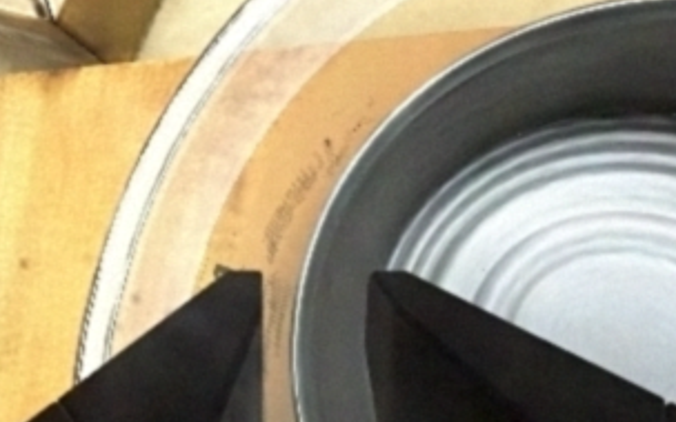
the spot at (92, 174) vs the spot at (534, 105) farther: The spot at (92, 174).
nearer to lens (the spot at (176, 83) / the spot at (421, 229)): The spot at (421, 229).
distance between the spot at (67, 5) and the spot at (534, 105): 113 mm.
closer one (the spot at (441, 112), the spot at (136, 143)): The spot at (441, 112).
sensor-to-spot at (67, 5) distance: 147 mm.
